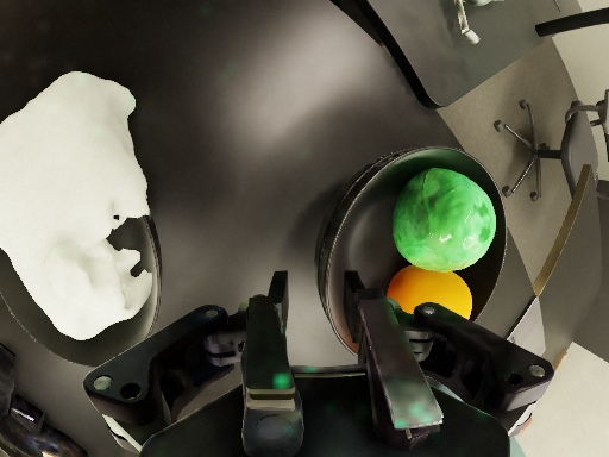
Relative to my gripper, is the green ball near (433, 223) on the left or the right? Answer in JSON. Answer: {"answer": "right"}
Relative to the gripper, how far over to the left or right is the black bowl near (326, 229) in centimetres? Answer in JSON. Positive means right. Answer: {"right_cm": 0.8}
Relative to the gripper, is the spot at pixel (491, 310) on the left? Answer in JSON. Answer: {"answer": false}
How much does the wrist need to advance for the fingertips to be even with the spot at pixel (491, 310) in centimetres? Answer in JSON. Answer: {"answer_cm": 16.3}
